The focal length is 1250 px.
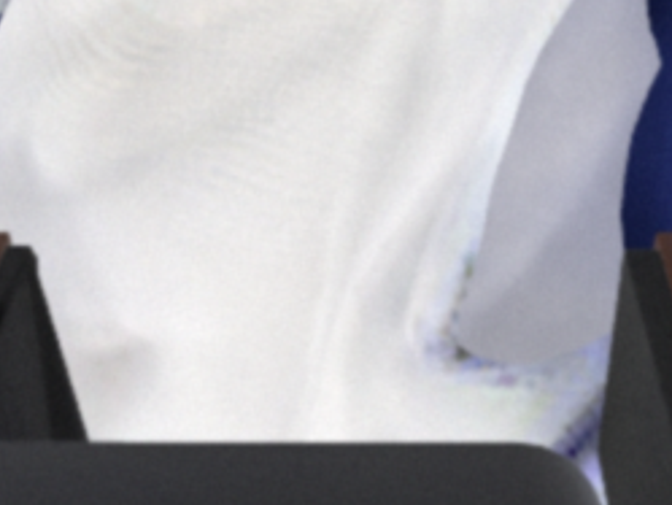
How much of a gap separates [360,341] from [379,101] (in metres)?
0.035

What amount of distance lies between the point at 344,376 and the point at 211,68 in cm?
4.3

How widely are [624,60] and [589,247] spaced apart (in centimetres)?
2.3

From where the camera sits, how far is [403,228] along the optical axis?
135 millimetres

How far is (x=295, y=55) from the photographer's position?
15.6 centimetres

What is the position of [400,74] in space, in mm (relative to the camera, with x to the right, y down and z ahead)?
(8, -22, 154)

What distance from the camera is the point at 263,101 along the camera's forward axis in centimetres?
15.6

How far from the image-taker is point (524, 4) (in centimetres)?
13.1

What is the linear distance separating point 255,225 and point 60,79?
3.0cm

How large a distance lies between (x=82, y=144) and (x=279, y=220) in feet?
0.085

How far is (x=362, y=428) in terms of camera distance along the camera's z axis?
13.7 cm

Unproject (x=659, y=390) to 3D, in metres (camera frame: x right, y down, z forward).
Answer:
(0.025, 0.010, 0.094)

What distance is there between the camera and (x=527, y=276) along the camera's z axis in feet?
0.434

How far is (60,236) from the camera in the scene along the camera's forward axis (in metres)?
0.161

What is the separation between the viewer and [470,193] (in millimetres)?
110

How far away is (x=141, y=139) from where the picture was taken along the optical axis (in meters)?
0.154

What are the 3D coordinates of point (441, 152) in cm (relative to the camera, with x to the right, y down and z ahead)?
(1.2, -1.1, 13.6)
